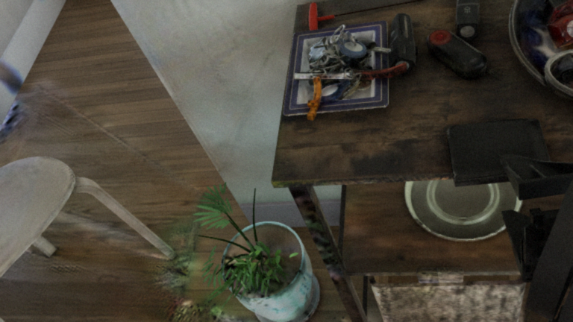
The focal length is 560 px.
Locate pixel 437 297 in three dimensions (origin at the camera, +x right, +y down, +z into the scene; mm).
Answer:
(283, 255, 1048)

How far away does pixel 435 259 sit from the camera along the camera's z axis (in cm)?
96.3

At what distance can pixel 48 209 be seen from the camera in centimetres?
119.4

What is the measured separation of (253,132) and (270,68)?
8.34 inches

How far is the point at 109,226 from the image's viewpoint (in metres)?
1.752

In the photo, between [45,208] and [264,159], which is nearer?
[45,208]

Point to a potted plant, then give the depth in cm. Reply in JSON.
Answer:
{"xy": [265, 268], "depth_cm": 127.0}

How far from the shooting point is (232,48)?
1.049 m

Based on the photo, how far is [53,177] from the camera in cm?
124.9

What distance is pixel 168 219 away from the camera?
170.6 centimetres

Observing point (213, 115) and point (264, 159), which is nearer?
point (213, 115)

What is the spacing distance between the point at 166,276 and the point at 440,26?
1093 mm

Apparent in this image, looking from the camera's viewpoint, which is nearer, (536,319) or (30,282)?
(536,319)

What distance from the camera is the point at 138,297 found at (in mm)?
1571

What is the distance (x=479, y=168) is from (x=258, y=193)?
882 mm

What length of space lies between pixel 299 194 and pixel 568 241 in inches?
23.01

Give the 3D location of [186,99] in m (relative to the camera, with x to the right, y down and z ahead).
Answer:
(-0.211, -0.131, 1.185)

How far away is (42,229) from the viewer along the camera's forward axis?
1.171 meters

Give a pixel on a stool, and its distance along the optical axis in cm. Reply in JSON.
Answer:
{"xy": [23, 185], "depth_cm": 125.7}
